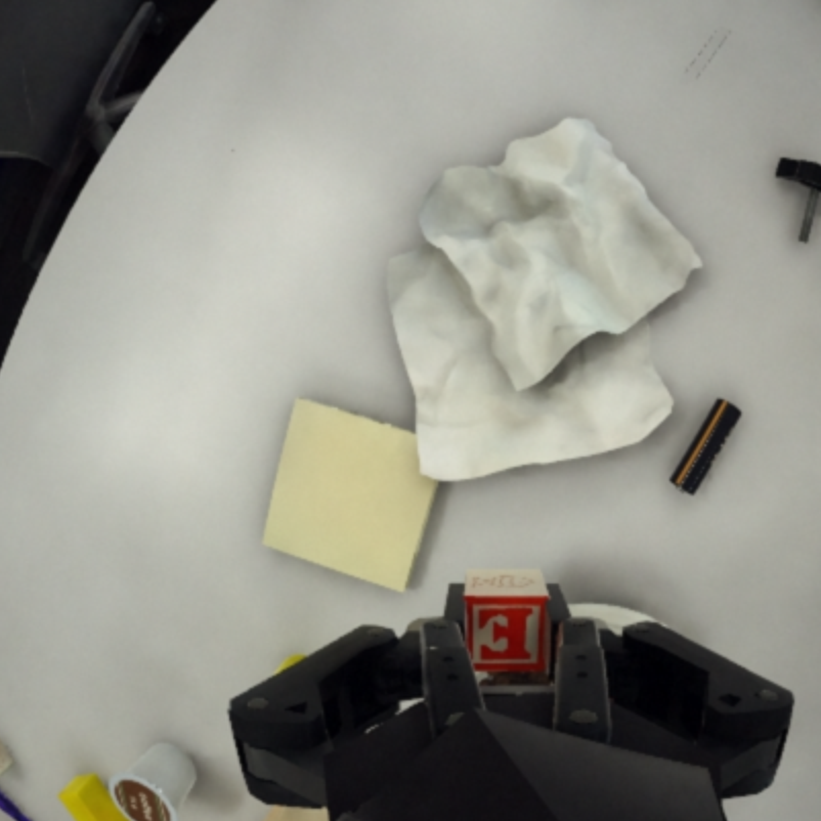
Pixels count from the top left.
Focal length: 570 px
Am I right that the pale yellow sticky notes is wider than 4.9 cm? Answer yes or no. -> Yes.
